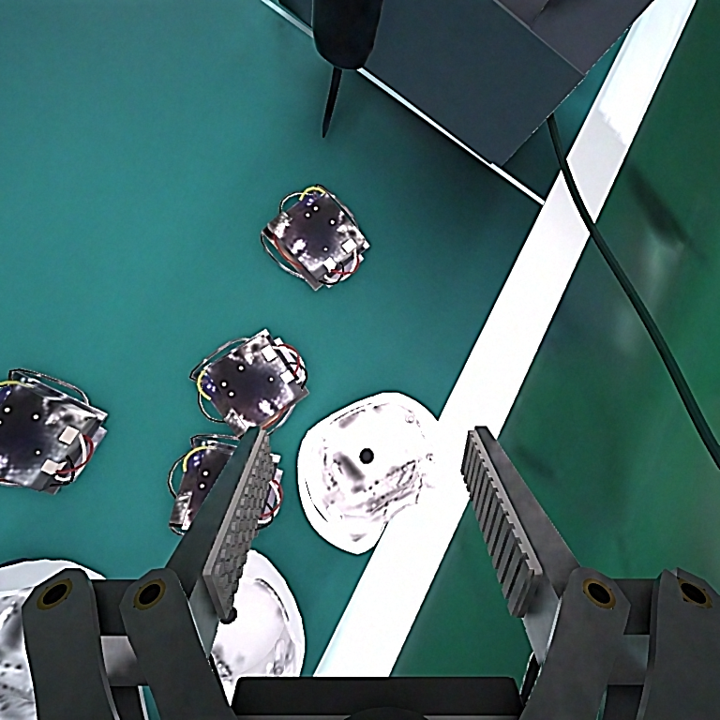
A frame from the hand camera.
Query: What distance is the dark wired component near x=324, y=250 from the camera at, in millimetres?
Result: 211
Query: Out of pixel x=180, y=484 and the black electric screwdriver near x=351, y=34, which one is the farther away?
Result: pixel x=180, y=484
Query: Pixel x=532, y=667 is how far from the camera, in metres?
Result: 0.082
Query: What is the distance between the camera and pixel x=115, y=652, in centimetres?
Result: 7.1
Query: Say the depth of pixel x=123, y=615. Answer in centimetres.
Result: 6.7
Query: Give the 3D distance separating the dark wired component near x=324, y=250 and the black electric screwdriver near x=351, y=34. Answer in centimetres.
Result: 10.4
